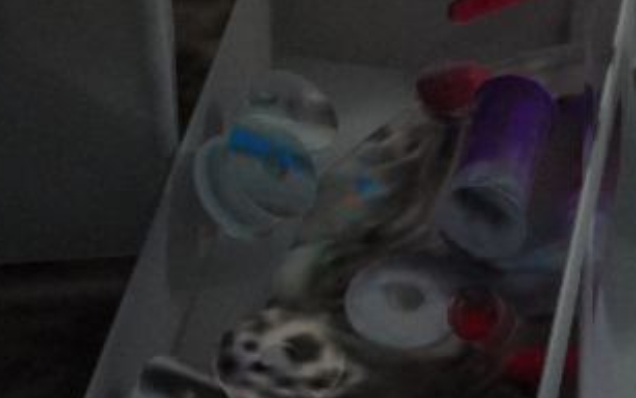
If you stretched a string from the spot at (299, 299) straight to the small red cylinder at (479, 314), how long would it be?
about 0.035 m

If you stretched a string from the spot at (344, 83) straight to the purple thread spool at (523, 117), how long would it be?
about 0.065 m

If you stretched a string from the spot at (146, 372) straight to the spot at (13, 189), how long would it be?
about 0.055 m

